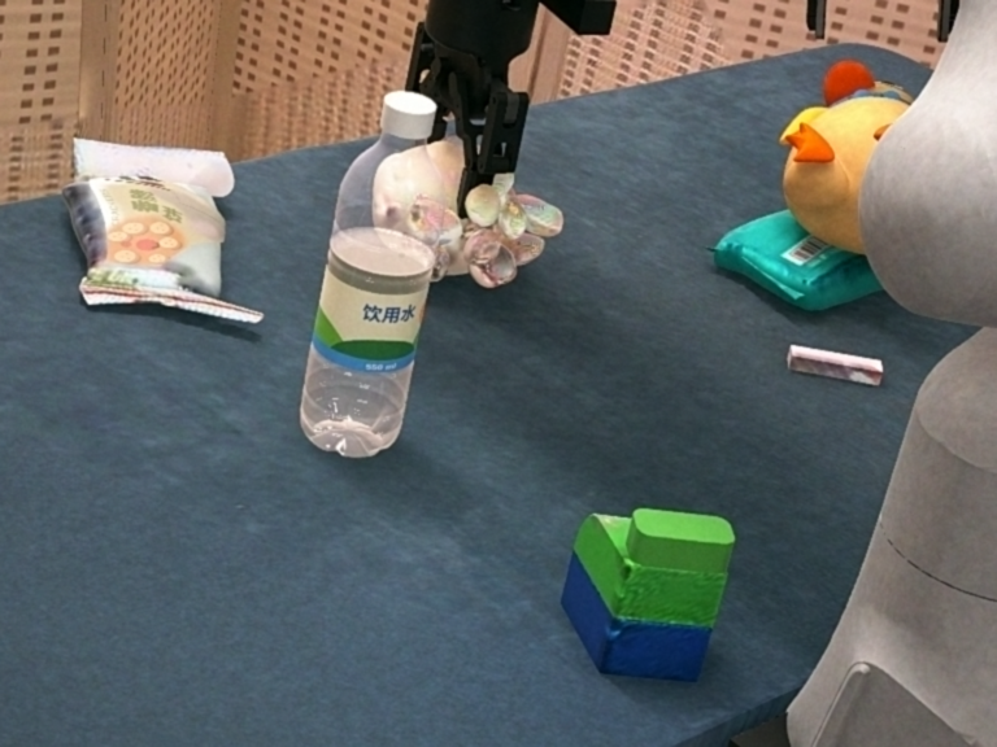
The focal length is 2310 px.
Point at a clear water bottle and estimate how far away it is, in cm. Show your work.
Position in the image: (357, 302)
Edges: (322, 285), (424, 304)
Apparent size = √((424 - 322)² + (304 - 285)²) = 104 px
True size ≈ 6.1 cm
Distance = focal length × true size / apparent size = 2310 × 6.1 / 104 = 135.5 cm
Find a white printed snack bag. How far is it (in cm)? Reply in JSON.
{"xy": [142, 223], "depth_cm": 156.8}
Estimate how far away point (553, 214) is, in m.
1.629
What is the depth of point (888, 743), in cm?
116.3
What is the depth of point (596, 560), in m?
1.269
